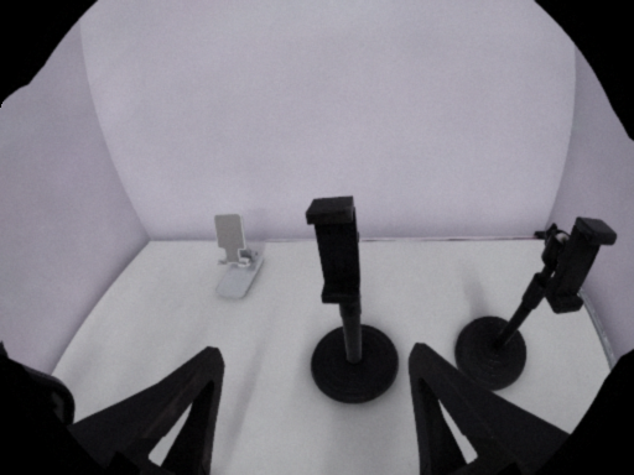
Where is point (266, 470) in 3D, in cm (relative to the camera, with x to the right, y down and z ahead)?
(-5.7, 26.3, 16.9)

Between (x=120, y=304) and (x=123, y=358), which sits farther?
(x=120, y=304)

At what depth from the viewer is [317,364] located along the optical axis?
266 mm

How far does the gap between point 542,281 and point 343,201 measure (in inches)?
7.82

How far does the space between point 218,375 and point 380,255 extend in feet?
1.26

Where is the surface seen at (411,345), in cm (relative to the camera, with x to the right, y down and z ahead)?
(12.8, 14.6, 27.8)

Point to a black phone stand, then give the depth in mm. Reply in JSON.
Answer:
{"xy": [365, 370], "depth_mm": 246}

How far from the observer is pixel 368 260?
428 millimetres

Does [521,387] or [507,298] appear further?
[507,298]

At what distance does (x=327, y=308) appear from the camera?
0.36 metres

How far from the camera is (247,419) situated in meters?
0.22

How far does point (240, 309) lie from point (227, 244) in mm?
122

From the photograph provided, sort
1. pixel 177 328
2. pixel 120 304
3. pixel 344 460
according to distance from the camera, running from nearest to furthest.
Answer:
pixel 344 460 → pixel 177 328 → pixel 120 304

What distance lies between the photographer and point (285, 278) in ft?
1.39

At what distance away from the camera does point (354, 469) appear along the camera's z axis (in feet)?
0.54

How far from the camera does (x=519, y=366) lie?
0.619 ft

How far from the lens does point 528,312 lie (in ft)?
0.53

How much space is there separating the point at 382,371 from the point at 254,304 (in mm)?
235
